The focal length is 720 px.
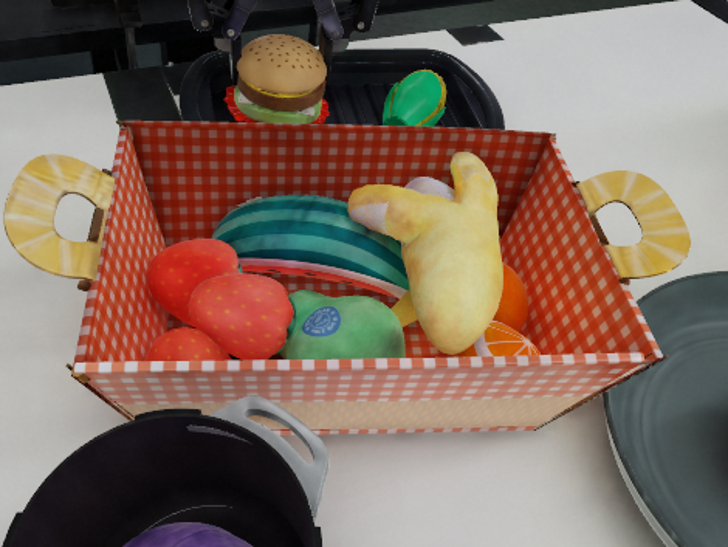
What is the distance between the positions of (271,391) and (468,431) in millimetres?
134

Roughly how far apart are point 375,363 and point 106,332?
128 mm

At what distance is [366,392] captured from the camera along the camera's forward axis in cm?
34.1

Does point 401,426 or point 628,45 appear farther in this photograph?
point 628,45

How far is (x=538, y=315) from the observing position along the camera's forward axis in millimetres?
424

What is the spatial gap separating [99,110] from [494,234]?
1.179ft

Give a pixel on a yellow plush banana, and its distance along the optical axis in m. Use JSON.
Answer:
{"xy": [467, 292], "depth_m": 0.367}

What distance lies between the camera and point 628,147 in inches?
24.92

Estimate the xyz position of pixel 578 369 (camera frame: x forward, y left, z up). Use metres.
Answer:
(0.332, -0.099, -0.045)

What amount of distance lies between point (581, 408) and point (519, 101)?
33.4 centimetres

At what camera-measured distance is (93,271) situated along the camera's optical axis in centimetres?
33.7

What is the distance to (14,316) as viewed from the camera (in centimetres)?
43.2

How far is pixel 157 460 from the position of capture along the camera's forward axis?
31.3 centimetres

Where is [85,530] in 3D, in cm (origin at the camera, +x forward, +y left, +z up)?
(30.8, 12.2, -11.3)

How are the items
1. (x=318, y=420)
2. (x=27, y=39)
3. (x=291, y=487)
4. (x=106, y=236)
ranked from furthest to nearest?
(x=27, y=39) > (x=318, y=420) > (x=106, y=236) > (x=291, y=487)

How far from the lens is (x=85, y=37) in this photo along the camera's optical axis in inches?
25.11

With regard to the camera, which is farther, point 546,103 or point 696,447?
point 546,103

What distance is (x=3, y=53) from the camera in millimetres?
616
